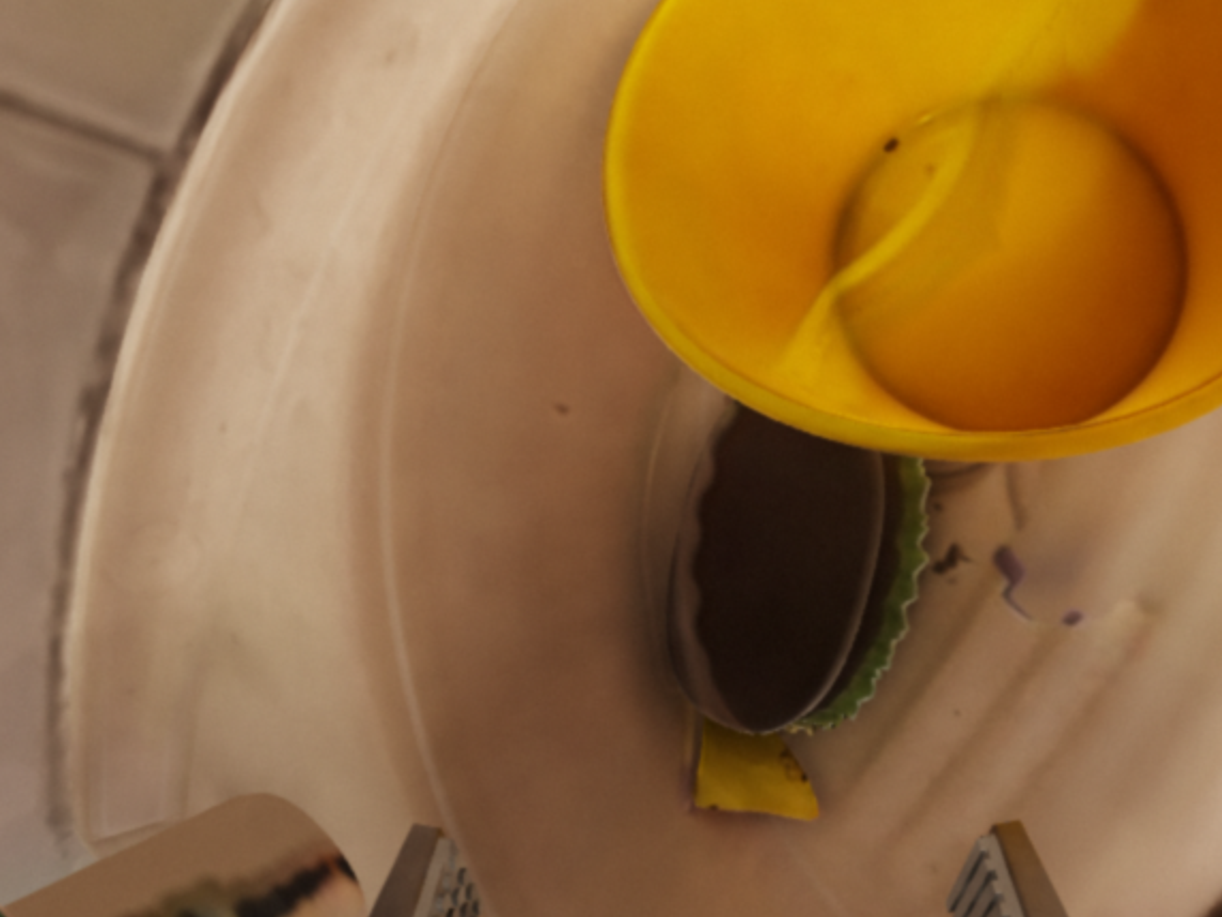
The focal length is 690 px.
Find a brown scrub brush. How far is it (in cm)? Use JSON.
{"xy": [838, 558], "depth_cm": 18.7}
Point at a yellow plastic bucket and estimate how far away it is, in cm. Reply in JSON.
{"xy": [958, 253], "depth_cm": 22.1}
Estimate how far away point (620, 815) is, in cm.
17.4
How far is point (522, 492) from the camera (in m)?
0.173
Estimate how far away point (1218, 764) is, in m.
0.152
